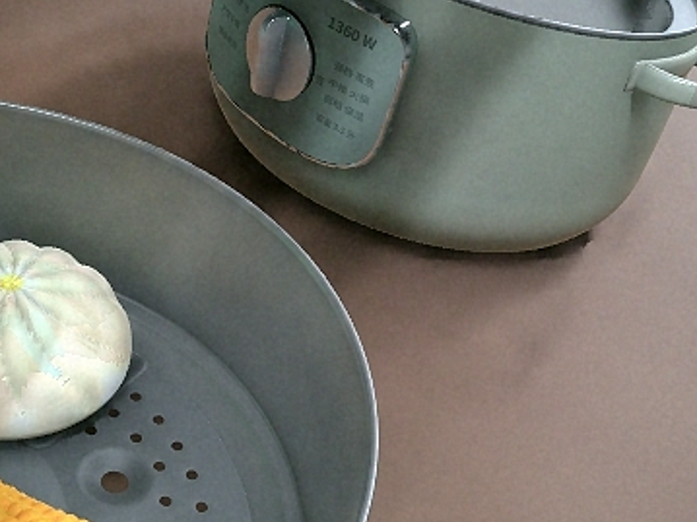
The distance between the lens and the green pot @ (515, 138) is 411 millimeters.
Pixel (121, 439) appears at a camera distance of 327 millimeters.
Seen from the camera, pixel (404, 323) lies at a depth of 424 millimeters.
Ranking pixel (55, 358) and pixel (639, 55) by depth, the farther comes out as pixel (639, 55).
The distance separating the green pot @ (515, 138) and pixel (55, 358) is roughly 217 millimeters.
